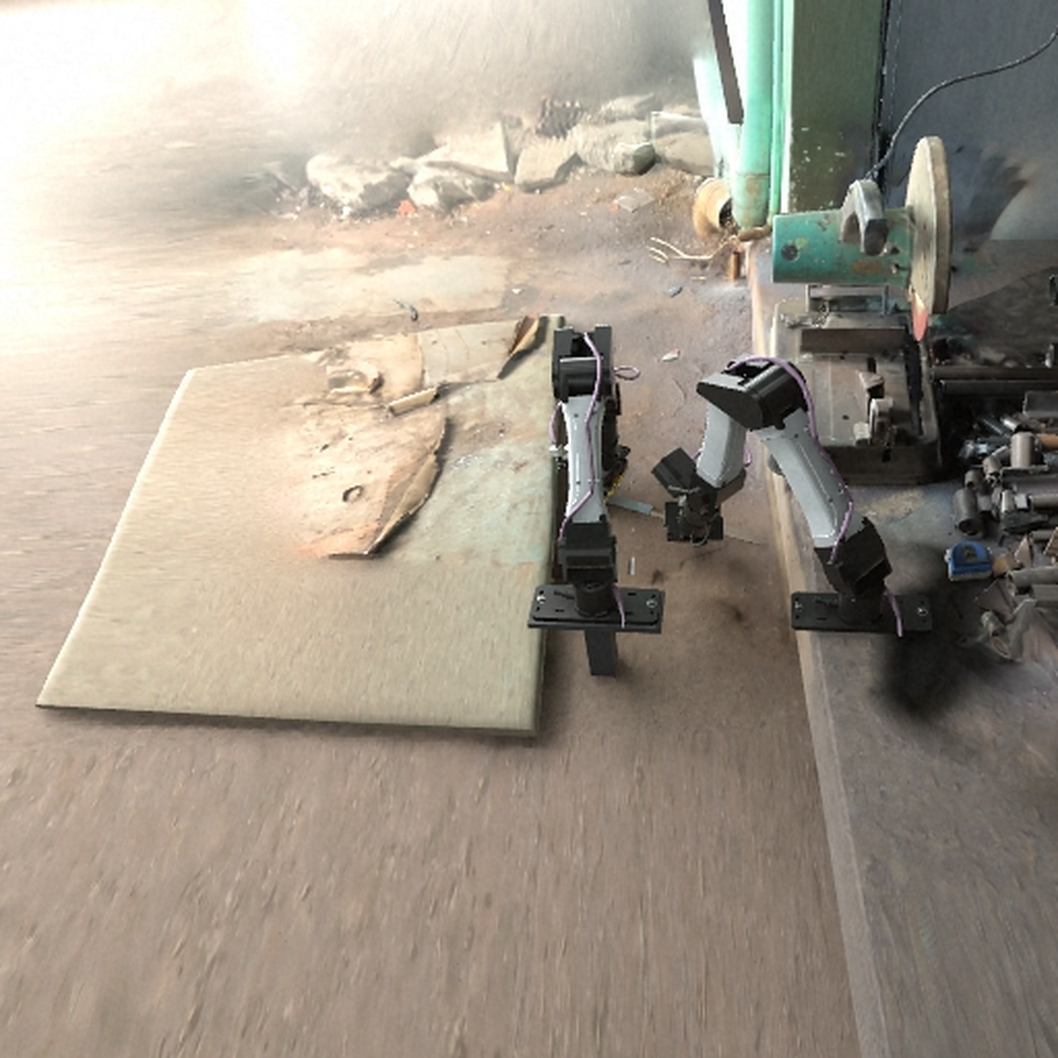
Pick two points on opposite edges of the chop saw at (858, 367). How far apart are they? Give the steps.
True size ~ 47.8 cm
Edge pixels: (855, 477), (864, 179)
Apparent size = sqrt((864 - 855)**2 + (477 - 179)**2) = 298 px
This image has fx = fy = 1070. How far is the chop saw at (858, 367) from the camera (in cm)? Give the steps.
Depth = focal length * true size / apparent size = 1070 * 47.8 / 298 = 171.6 cm
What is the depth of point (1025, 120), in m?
2.085
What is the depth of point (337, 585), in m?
1.957
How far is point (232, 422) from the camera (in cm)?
237.8
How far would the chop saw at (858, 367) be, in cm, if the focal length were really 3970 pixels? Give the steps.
Depth = focal length * true size / apparent size = 3970 * 47.8 / 298 = 636.8 cm
